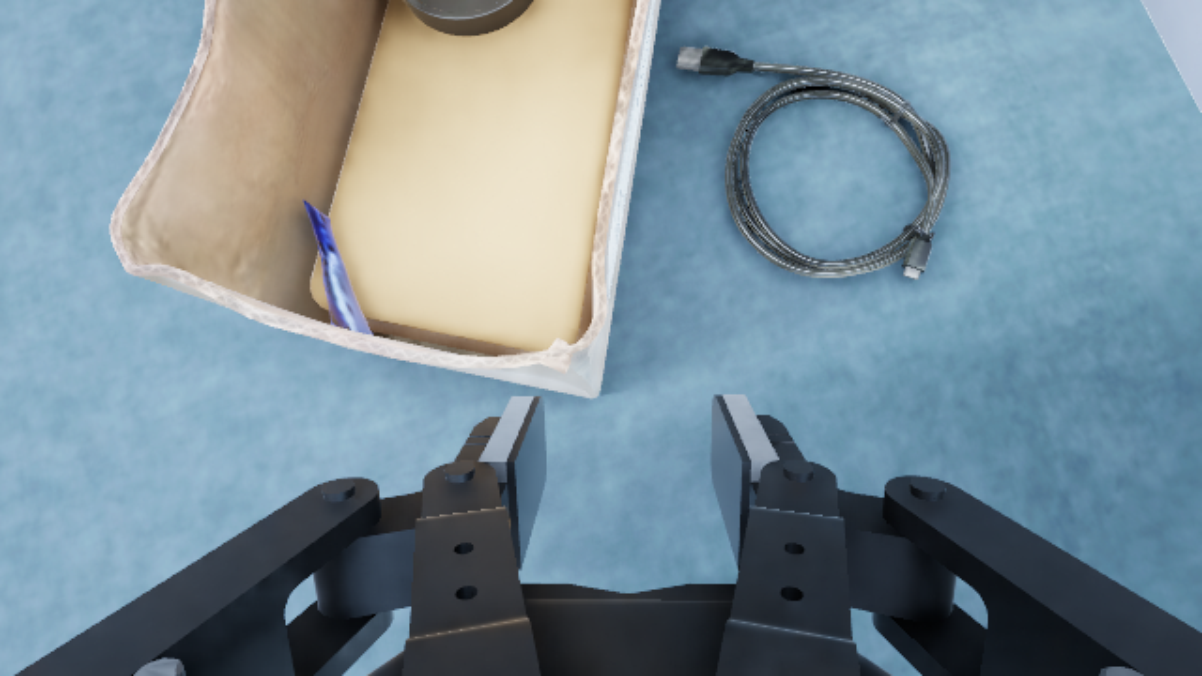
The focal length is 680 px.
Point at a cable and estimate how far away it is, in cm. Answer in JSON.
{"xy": [936, 179], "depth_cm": 34.4}
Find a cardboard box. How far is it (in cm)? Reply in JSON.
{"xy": [250, 111], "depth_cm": 24.4}
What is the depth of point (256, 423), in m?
0.36
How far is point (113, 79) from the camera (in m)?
0.40
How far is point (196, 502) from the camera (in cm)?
35.2
